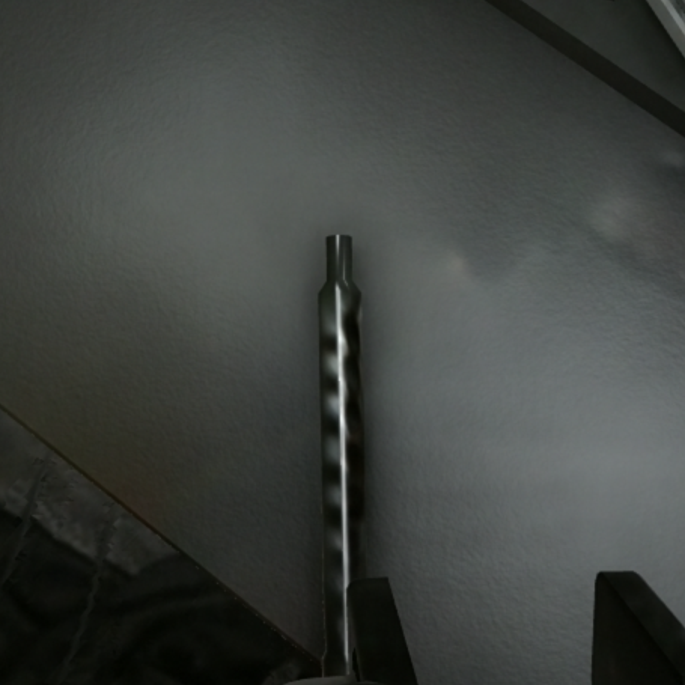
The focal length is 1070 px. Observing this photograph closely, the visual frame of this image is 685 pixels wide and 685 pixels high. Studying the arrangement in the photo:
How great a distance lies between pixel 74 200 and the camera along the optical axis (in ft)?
0.85

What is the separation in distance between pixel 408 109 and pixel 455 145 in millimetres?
14

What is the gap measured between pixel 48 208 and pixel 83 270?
18mm

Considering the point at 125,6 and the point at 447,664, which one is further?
the point at 125,6

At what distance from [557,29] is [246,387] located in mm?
108

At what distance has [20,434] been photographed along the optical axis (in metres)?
1.12

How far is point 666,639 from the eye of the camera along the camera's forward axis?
14.0 cm

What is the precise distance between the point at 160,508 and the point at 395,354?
0.07m

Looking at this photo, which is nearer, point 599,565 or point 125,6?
point 599,565

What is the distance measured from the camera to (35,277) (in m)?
0.26

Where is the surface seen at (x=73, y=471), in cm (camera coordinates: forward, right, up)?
(111.4, -28.2, -13.6)

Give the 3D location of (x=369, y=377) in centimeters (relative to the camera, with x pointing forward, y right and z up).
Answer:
(25.0, 0.6, -0.8)

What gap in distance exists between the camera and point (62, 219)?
0.26m

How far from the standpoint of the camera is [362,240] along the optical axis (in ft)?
0.83

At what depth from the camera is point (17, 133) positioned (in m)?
0.26

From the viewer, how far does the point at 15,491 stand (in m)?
1.12

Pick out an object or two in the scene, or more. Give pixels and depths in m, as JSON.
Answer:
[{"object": "dark spiral rod", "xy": [350, 541], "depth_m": 0.236}]
